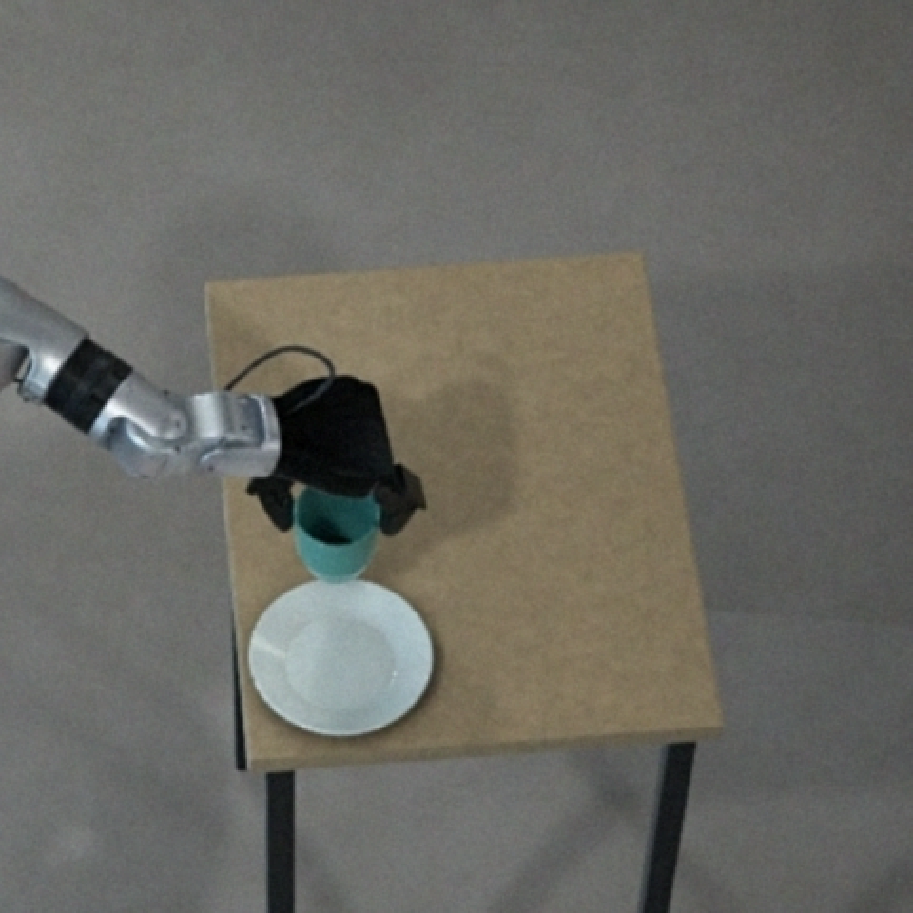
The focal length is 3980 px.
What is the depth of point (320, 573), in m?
2.919
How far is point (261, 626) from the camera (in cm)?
294.8
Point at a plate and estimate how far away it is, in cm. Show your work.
Position in the image: (316, 653)
Opposite edges: (249, 662), (431, 652)
Size in pixels = √((431 - 249)² + (662 - 652)²) = 182 px
True size ≈ 13.4 cm
Depth = focal length × true size / size in pixels = 3980 × 13.4 / 182 = 293.0 cm
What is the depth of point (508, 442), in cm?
305.6
